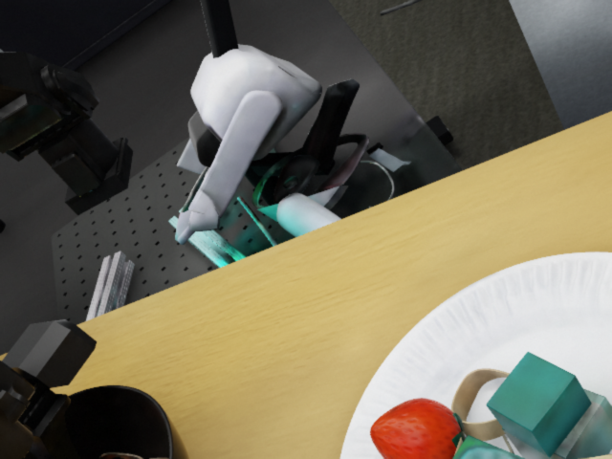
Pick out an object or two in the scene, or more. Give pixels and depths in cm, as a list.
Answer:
- teal block (542, 410): 48.3 cm
- white rounded cylinder (311, 215): 93.1 cm

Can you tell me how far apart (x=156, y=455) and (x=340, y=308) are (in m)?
0.151

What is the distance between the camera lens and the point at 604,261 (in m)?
0.575

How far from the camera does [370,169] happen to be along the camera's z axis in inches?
42.10

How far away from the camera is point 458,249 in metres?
0.674

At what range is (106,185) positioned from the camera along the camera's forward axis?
979mm

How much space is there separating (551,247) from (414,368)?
113 mm

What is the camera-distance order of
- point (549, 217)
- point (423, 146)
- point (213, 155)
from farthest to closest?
point (423, 146), point (213, 155), point (549, 217)

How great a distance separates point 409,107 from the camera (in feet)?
3.625

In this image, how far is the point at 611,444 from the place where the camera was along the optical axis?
510mm

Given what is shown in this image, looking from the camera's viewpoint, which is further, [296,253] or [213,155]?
[213,155]

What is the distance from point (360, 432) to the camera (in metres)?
0.591

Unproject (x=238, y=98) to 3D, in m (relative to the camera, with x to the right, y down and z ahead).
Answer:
(-0.058, -0.111, 0.904)

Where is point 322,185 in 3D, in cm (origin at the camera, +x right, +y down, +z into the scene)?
(1.6, -4.2, 102.0)

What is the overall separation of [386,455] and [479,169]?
0.817ft

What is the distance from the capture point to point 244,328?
73.8cm

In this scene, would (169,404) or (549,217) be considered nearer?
(549,217)

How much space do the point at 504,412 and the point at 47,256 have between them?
927 millimetres
